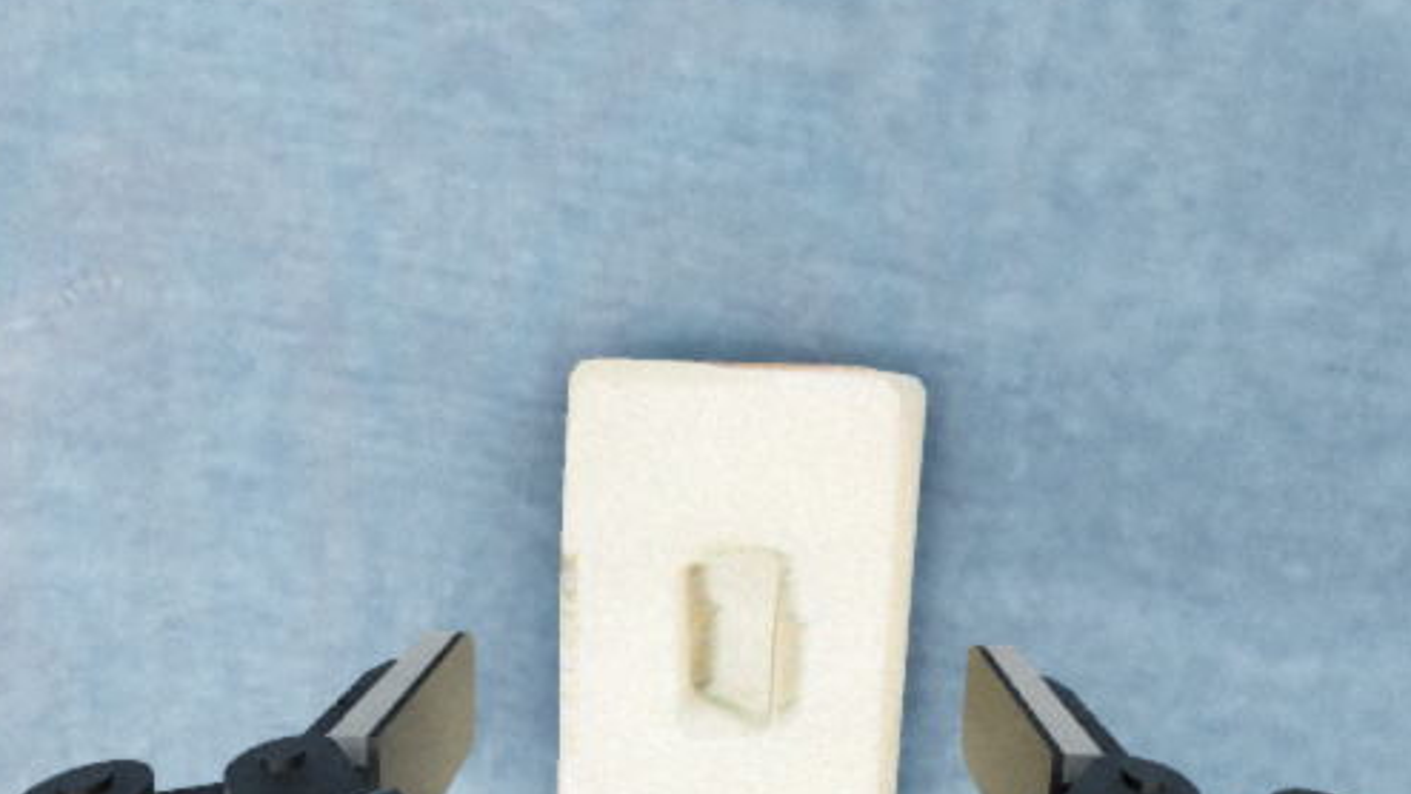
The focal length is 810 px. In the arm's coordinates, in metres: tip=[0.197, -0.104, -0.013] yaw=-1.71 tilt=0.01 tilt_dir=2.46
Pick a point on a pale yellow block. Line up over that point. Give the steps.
Pale yellow block: at (764, 578)
Spot straight below the gripper: (724, 612)
Error right in the picture ≈ 0.009 m
Error up in the picture ≈ 0.008 m
Picture right, in the arm's axes = (cos(yaw), sin(yaw)) = (cos(-1.71), sin(-1.71)) = (-0.139, -0.990)
Picture up, in the arm's axes = (-sin(yaw), cos(yaw)) = (0.990, -0.139)
Move = error right * picture right + error up * picture up = 0.009 * (-0.139, -0.990) + 0.008 * (0.990, -0.139) = (0.007, -0.010) m
New position = tip + move = (0.197, -0.104) + (0.007, -0.010) = (0.204, -0.114) m
Length of the move = sqrt(0.007^2 + (-0.010)^2) = 0.012 m
Lined up before the move (within 0.02 m)? 0.012 < 0.02, so yes
